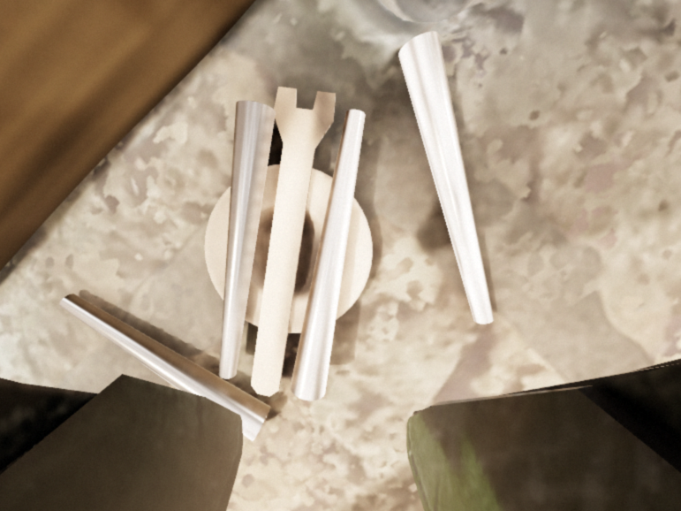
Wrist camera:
Input: What's the remaining forward stroke to the shiny tube at pixel x=321, y=337? Report lengths in m.
Output: 0.073 m
Input: How far do the fingertips need to slide left or right to match up with the spanner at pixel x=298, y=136? Report lengths in m.
Output: 0.012 m to the left
Input: Tell me how to nudge the arm so it's aiming right at point x=136, y=97. Report lengths in m.
Output: 0.107 m to the left, 0.116 m up
